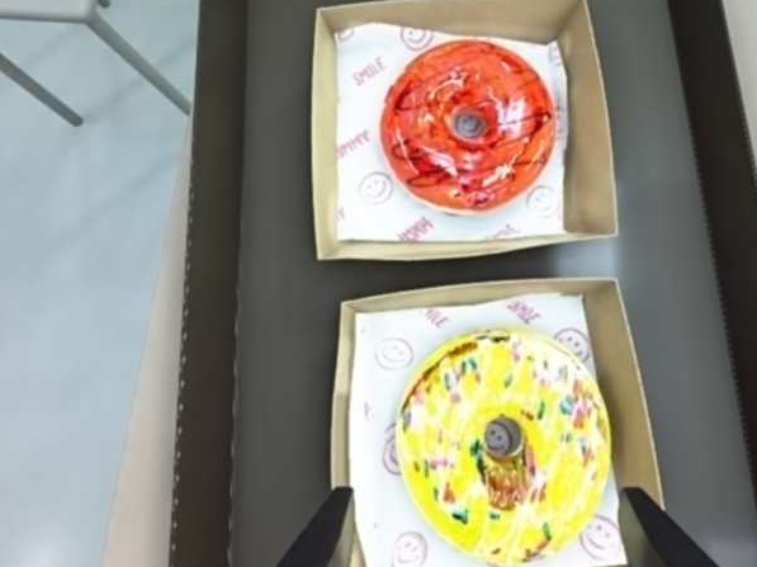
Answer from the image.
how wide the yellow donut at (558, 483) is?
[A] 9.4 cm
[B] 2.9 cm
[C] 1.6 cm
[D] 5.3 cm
A
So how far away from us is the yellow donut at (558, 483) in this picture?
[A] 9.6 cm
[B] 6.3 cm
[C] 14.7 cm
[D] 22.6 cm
D
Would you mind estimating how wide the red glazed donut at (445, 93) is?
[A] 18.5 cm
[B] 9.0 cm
B
